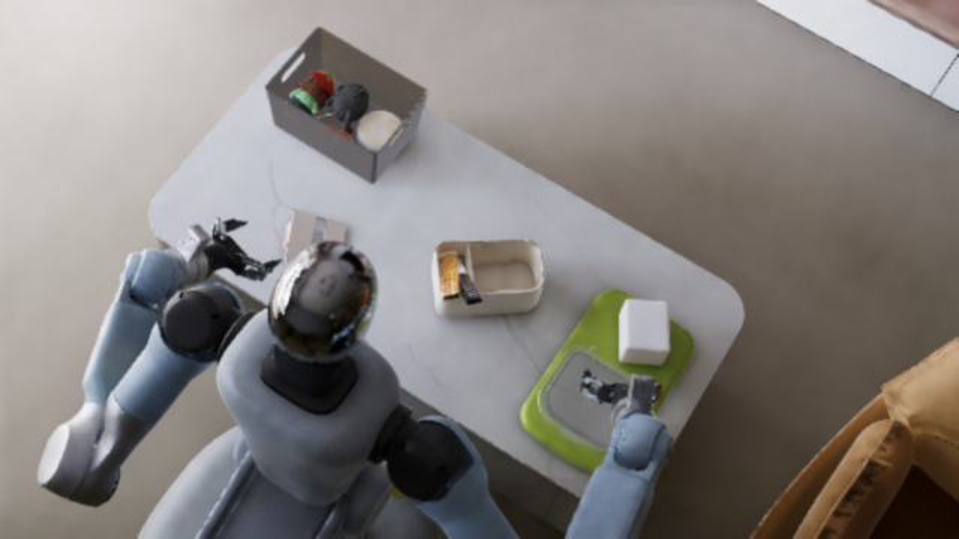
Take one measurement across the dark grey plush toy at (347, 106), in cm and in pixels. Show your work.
Physical span: about 8.8 cm
Endpoints: (337, 119), (364, 88)
Span in the image = sqrt((364 - 337)^2 + (119 - 88)^2) = 41 px
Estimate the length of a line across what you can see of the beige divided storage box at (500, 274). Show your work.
Physical span: about 22.7 cm
Endpoints: (433, 279), (545, 272)
Span in the image = sqrt((545 - 433)^2 + (279 - 272)^2) = 112 px
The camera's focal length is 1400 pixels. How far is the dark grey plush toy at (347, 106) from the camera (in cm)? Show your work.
Distance from the camera = focal length * physical span / span in the image = 1400 * 8.8 / 41 = 300.5 cm
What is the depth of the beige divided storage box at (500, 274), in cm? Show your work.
Distance from the camera = focal length * physical span / span in the image = 1400 * 22.7 / 112 = 283.8 cm
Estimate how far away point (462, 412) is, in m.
2.760
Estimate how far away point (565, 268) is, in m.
2.926
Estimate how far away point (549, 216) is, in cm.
297.9
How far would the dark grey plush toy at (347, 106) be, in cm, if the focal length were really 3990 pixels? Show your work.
Distance from the camera = focal length * physical span / span in the image = 3990 * 8.8 / 41 = 856.4 cm
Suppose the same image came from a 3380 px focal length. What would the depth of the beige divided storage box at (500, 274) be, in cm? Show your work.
Distance from the camera = focal length * physical span / span in the image = 3380 * 22.7 / 112 = 685.1 cm
